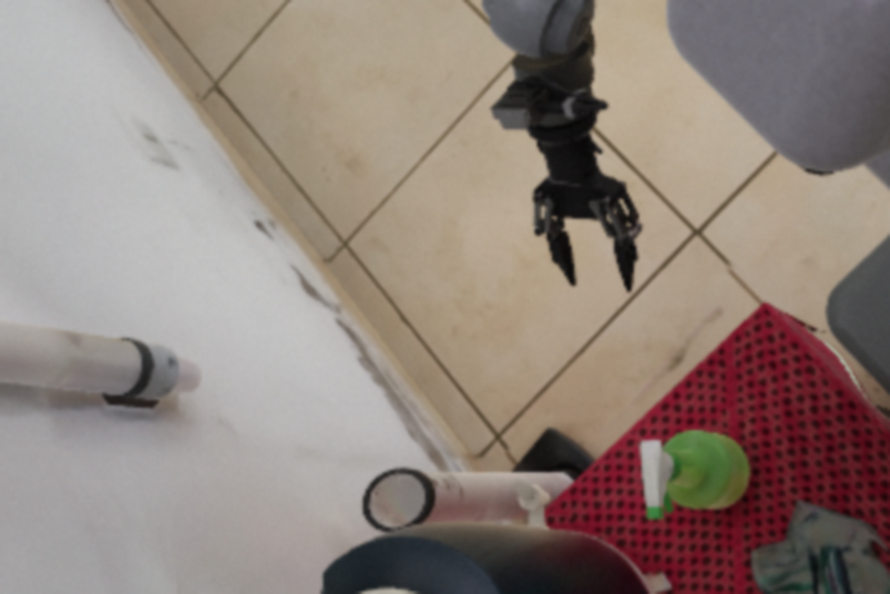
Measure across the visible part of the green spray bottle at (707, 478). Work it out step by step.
Actual size ~ 7.9 cm
Opposite edges: (707, 433), (707, 508)
Apparent size = 508 - 433 = 75 px
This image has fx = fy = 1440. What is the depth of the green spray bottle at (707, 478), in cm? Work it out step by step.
Depth = focal length * actual size / apparent size = 1440 * 7.9 / 75 = 151.7 cm
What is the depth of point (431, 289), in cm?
268.7
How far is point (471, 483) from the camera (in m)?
2.062
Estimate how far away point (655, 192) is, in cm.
252.3
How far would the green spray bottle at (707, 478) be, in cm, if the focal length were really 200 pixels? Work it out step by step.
Depth = focal length * actual size / apparent size = 200 * 7.9 / 75 = 21.1 cm
